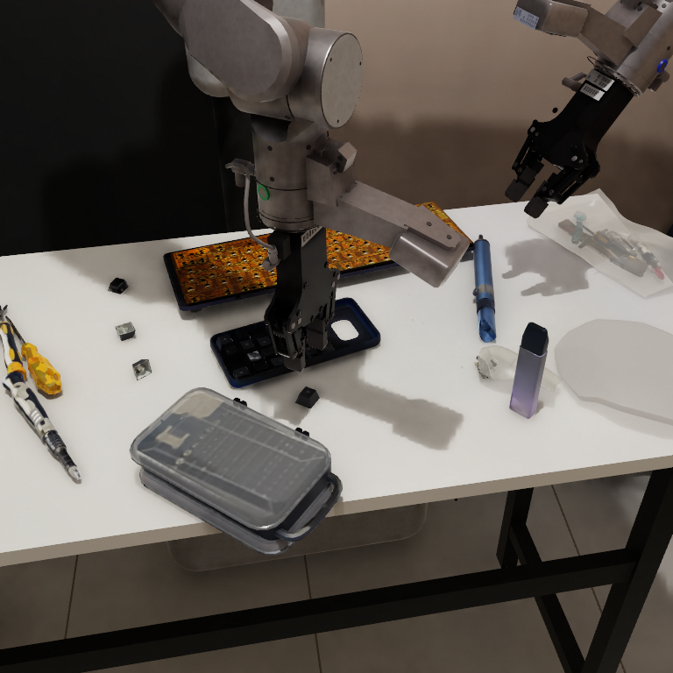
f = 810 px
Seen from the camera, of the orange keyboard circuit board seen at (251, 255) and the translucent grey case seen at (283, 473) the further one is the orange keyboard circuit board.
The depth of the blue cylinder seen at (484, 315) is 87.5 centimeters.
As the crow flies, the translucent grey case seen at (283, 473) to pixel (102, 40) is 111.0 centimeters.
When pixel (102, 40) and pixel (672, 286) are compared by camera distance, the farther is pixel (102, 40).
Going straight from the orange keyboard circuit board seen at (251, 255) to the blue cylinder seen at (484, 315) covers 28.9 centimeters.
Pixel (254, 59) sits 53.8 centimeters from the camera.
